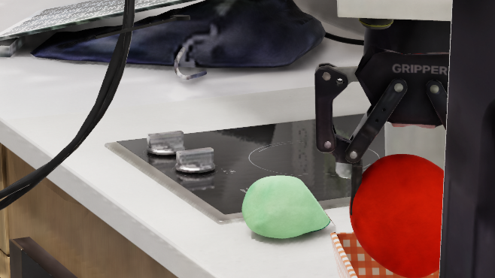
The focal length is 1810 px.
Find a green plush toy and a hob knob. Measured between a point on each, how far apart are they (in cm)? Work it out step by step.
Green plush toy: at (299, 216), depth ≈ 170.3 cm
Hob knob: at (161, 148), depth ≈ 197.0 cm
Gap in the image plane ≈ 18.4 cm
Depth gap = 197.0 − 170.3 = 26.7 cm
Distance = √(gap in the image plane² + depth gap²) = √(18.4² + 26.7²) = 32.4 cm
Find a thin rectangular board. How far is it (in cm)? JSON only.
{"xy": [60, 21], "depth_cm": 244.7}
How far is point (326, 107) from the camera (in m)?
1.247
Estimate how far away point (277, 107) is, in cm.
219.9
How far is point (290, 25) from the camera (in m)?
2.396
